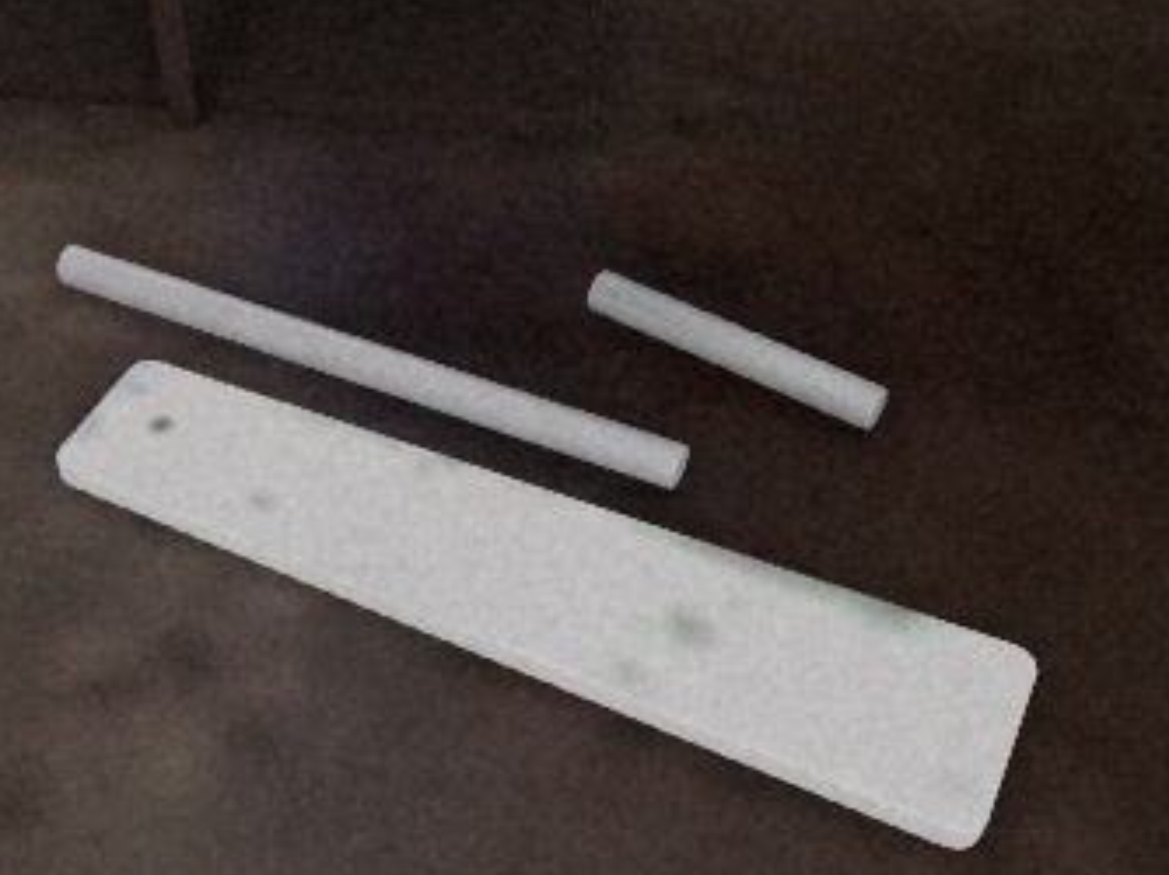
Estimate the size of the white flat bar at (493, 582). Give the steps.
Real span ≈ 20.1 cm
Edges: (67, 441), (1011, 755)
Span in the image = √((1011 - 67)² + (755 - 441)²) = 995 px
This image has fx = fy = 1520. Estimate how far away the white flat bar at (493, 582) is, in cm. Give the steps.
Depth = focal length × real span / span in the image = 1520 × 20.1 / 995 = 30.7 cm
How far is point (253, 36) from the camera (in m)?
0.438
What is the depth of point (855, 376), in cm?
33.8
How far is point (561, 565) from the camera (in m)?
0.307
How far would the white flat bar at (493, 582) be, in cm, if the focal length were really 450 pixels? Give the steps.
Depth = focal length × real span / span in the image = 450 × 20.1 / 995 = 9.1 cm
